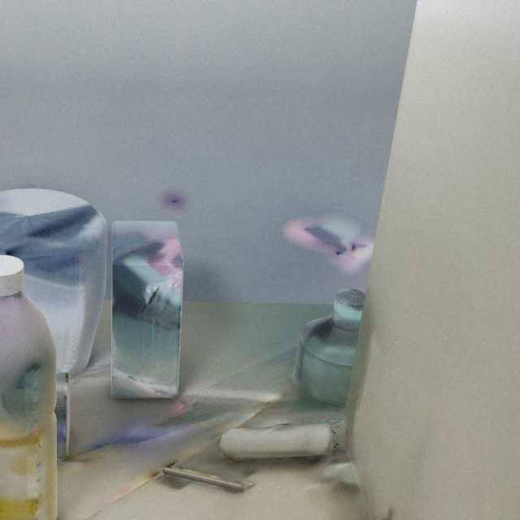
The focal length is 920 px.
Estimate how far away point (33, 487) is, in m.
0.691
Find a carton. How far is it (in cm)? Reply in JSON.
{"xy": [155, 375], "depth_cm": 88.4}
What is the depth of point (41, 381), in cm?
65.2
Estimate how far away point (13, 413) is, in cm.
65.1
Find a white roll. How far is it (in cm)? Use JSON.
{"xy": [298, 437], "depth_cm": 81.3}
